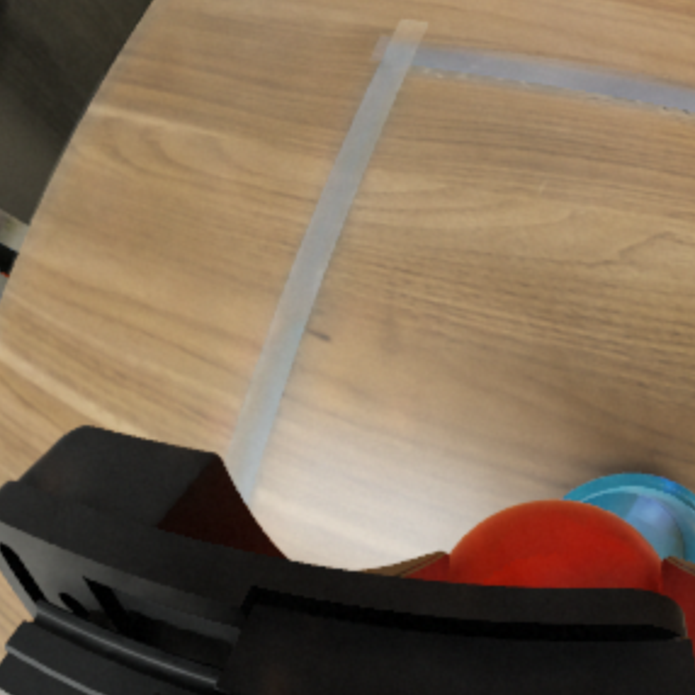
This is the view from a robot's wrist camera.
range to the point at 377,343 - 28.3 cm
distance from camera to the point at 195,183 - 33.7 cm
the point at 307,78 depth (from camera) - 32.8 cm
deeper object, the point at 20,59 vs the point at 329,399 - The point at 20,59
camera depth of the point at 674,105 - 25.6 cm
distance between the point at 307,78 and the point at 195,183 - 8.8 cm
